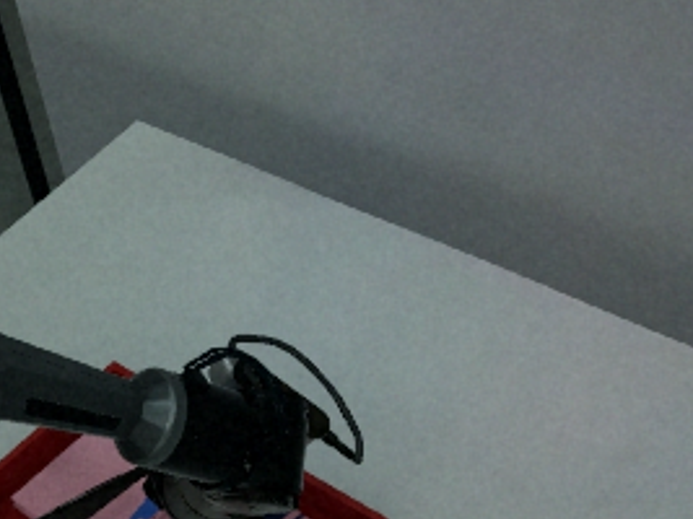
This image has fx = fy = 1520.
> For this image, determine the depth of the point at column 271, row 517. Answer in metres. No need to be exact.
1.2
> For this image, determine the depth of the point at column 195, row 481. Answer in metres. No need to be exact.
0.9
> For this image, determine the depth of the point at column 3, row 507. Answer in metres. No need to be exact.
1.3
